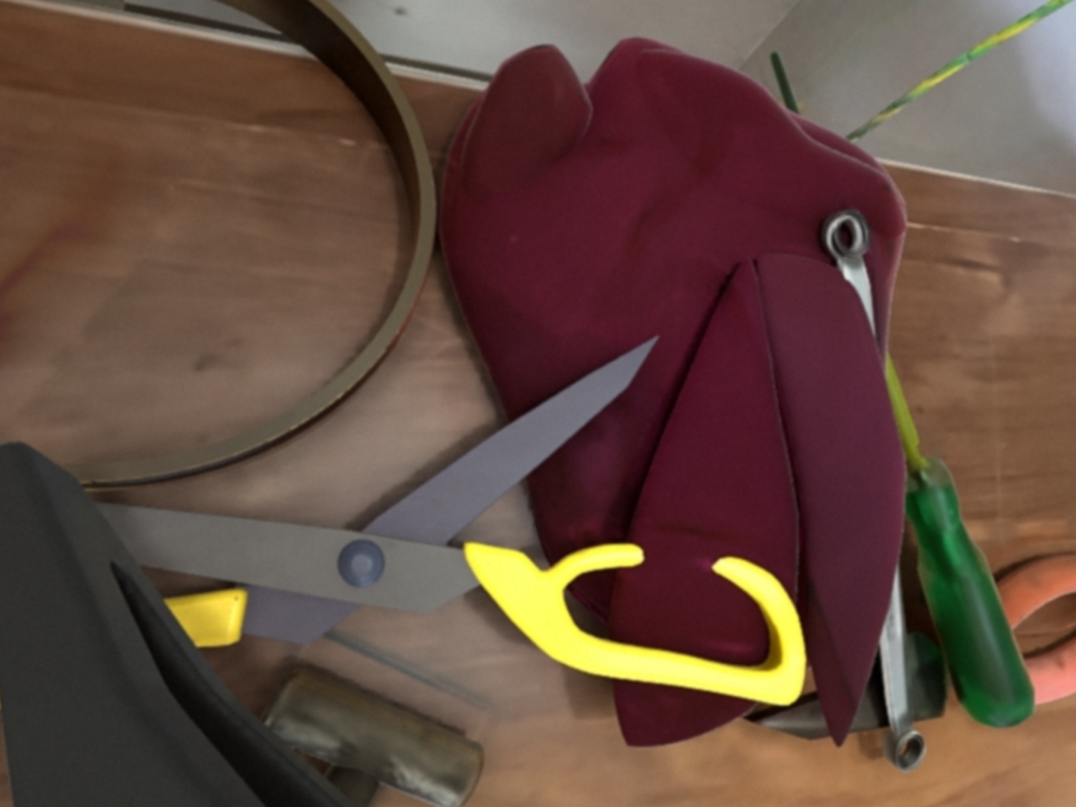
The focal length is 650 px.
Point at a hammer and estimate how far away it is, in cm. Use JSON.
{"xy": [403, 759], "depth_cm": 18.4}
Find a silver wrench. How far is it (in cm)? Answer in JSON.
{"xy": [895, 622], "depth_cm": 25.6}
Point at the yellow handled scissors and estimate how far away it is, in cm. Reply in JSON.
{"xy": [298, 593], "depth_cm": 18.5}
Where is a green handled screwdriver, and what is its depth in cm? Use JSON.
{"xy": [936, 520], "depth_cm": 27.0}
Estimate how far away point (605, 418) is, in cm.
22.6
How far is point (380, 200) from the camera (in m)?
0.241
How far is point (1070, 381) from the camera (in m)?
0.374
